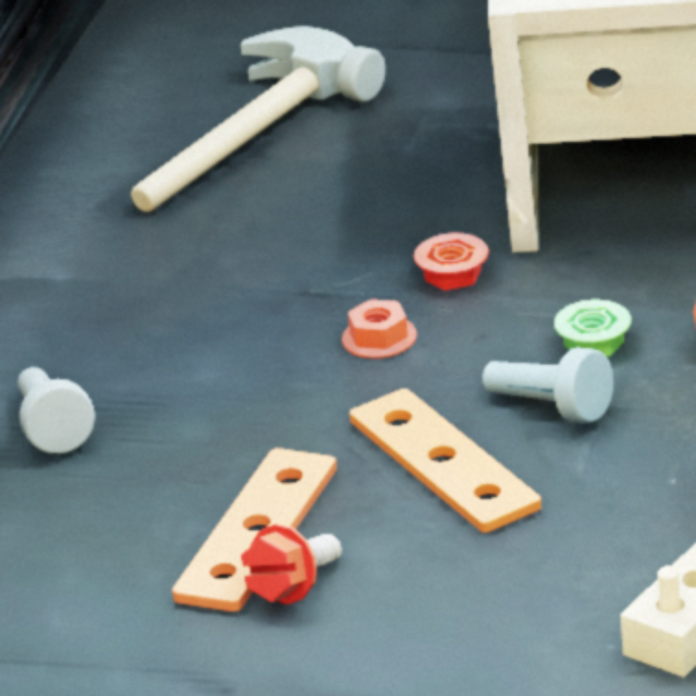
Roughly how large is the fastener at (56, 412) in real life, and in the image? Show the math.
True size ≈ 3.4 cm
Edges: (55, 379), (59, 454)
Size in pixels = √((59 − 55)² + (454 − 379)²) = 75 px
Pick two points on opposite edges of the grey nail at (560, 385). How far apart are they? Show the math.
True size ≈ 5.9 cm
Edges: (484, 385), (612, 385)
Size in pixels = 612 − 484 = 128 px
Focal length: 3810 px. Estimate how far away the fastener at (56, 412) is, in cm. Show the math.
Distance from the camera = focal length × true size / size in pixels = 3810 × 3.4 / 75 = 172.7 cm
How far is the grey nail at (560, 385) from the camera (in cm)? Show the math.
Distance from the camera = focal length × true size / size in pixels = 3810 × 5.9 / 128 = 175.6 cm
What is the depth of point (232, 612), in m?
1.584
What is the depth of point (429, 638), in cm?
155.4
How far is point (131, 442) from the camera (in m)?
1.697
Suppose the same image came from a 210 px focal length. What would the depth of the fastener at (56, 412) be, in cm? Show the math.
Distance from the camera = focal length × true size / size in pixels = 210 × 3.4 / 75 = 9.5 cm
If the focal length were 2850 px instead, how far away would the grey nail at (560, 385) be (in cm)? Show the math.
Distance from the camera = focal length × true size / size in pixels = 2850 × 5.9 / 128 = 131.4 cm
